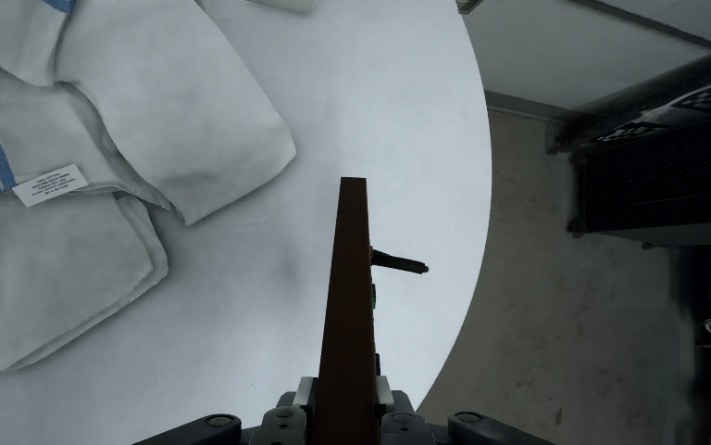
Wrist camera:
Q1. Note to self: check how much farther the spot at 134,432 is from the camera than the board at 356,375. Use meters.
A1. 0.246 m

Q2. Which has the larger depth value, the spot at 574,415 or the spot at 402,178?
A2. the spot at 574,415

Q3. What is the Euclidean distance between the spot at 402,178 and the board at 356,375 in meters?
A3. 0.385 m

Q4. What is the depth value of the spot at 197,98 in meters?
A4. 0.374 m

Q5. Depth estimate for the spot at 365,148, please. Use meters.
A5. 0.500 m

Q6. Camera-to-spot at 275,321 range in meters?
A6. 0.447 m

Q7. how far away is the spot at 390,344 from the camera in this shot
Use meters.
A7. 0.489 m

